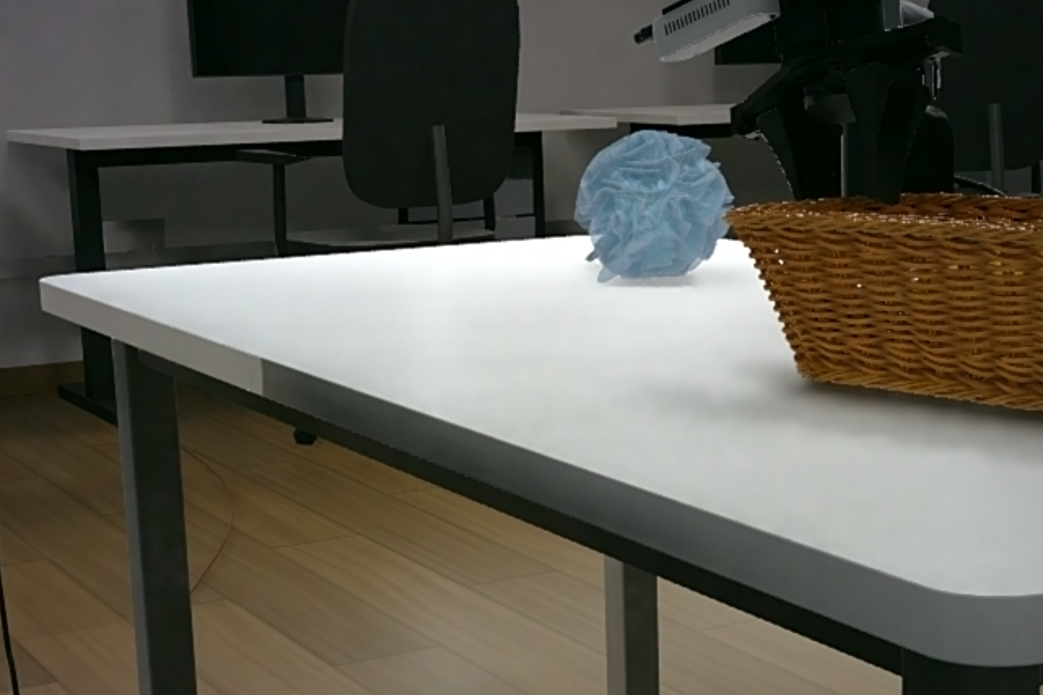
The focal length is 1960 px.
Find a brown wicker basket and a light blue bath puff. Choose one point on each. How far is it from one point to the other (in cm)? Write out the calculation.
Brown wicker basket: pixel (838, 236), depth: about 99.7 cm
Light blue bath puff: pixel (674, 187), depth: about 153.0 cm
Offset in the image plane: about 13.2 cm
Depth offset = 153.0 - 99.7 = 53.3 cm
Total distance = sqrt(offset in the image plane^2 + depth offset^2) = sqrt(13.2^2 + 53.3^2) = 54.9 cm
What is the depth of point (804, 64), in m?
1.13
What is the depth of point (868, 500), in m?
0.80
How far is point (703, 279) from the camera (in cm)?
154.9
